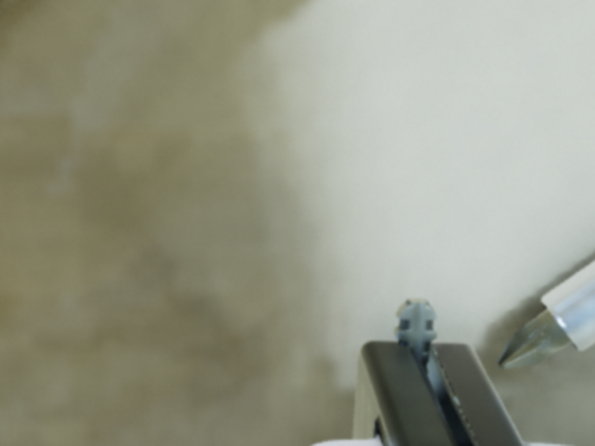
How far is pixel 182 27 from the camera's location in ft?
0.584

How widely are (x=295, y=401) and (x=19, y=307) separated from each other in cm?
4.9

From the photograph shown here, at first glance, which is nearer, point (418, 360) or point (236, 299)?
point (418, 360)

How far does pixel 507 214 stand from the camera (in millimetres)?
191

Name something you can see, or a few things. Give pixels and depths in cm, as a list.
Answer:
- keys (408,332): 16.3 cm

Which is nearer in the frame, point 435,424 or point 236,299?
point 435,424

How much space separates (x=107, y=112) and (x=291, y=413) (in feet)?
0.196

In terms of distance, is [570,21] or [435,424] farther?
[570,21]

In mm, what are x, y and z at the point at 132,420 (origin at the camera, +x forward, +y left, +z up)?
(195, 28, -33)

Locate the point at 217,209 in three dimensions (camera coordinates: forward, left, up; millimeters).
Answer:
(186, 13, 2)

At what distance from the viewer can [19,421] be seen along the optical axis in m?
0.193

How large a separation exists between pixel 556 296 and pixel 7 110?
3.52 inches

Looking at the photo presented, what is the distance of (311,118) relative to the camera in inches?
7.23

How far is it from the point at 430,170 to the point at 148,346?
2.15 inches

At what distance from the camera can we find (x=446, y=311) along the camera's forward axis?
0.638 ft

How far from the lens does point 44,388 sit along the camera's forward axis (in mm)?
192

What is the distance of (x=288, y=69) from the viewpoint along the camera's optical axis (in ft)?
0.595

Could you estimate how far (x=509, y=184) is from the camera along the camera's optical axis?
190 mm
